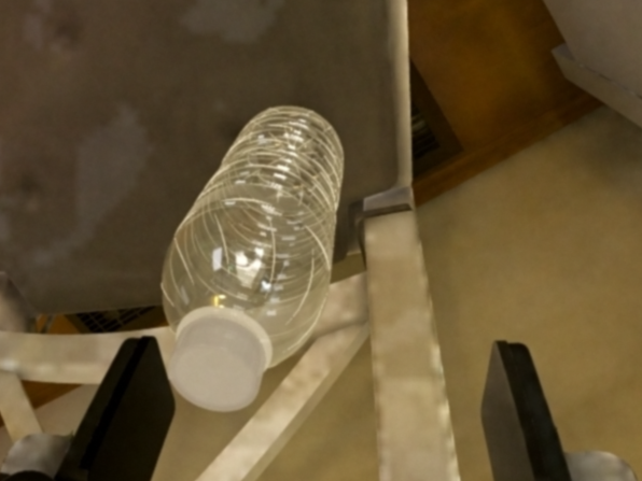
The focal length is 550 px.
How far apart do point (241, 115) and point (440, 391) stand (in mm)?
191

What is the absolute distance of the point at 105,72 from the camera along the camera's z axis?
0.308 metres

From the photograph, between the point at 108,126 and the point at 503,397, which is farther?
the point at 108,126

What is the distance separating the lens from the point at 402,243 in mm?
323

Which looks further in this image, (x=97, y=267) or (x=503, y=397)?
(x=97, y=267)

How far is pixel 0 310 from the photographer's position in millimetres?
393

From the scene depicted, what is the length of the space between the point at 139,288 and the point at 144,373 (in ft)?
0.999

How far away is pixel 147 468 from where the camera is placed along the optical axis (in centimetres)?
9.9

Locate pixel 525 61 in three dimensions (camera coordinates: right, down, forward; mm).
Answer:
(302, -266, 751)

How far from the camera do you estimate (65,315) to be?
1049mm

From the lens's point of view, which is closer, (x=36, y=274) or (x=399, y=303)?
(x=399, y=303)

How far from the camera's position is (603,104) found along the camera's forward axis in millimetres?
742

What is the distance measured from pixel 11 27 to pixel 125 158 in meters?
0.116

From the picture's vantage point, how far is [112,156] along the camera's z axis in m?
0.335

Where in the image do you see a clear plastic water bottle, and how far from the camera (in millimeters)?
(274, 193), 205 millimeters

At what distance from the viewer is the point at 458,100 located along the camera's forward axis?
0.790m

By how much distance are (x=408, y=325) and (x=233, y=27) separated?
188 mm

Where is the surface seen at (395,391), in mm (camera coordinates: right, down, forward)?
(34, 71, 249)
